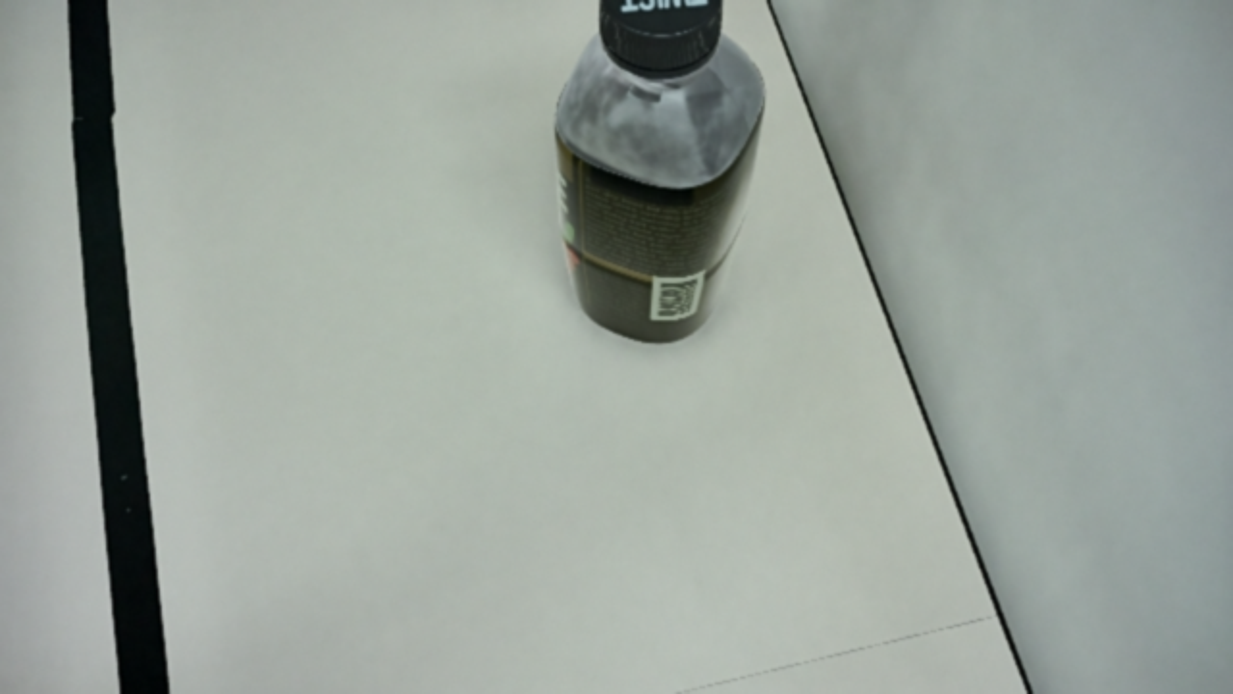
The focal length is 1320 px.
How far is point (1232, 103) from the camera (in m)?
0.289
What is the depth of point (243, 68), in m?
0.600
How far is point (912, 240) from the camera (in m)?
0.502
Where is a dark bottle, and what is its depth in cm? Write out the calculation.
Pixel: (657, 276)
Edge pixels: (557, 186), (750, 186)
Size in the image = 750 - 557 = 193 px
True size ≈ 6.8 cm
Distance = focal length * true size / size in the image = 1320 * 6.8 / 193 = 46.5 cm
